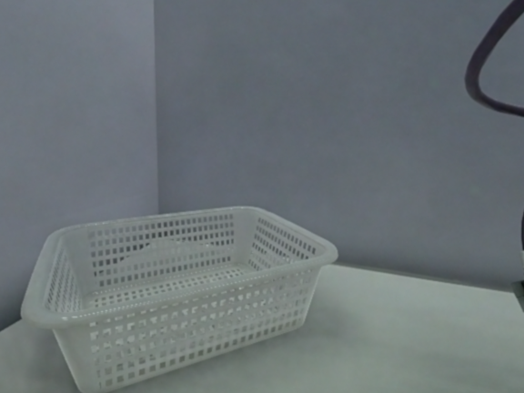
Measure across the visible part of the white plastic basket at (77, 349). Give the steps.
Physical size ≈ 34.1 cm
Edges: (36, 326), (314, 233)
Apparent size = √((314 − 36)² + (326 − 233)²) = 293 px
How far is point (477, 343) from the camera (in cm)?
38.7
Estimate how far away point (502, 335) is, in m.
0.40
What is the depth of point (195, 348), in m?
0.34
